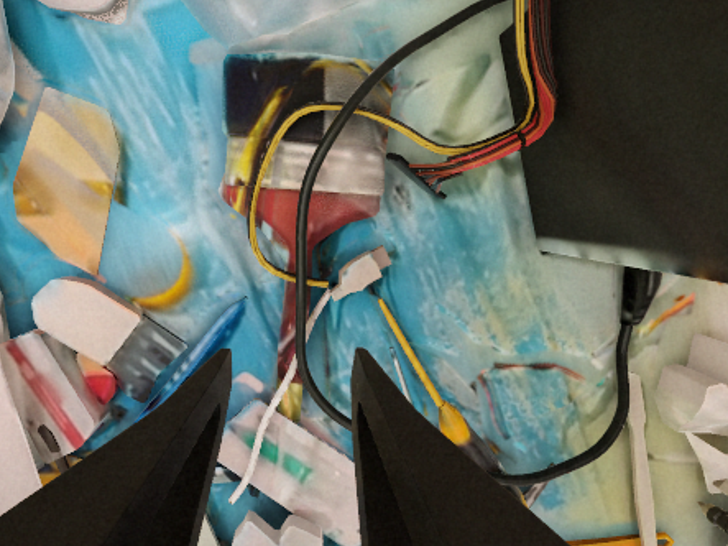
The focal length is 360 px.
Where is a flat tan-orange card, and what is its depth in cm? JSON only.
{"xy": [59, 173], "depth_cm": 23.8}
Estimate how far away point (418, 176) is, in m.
0.223
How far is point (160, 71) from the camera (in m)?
0.236
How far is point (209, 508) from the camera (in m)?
0.267
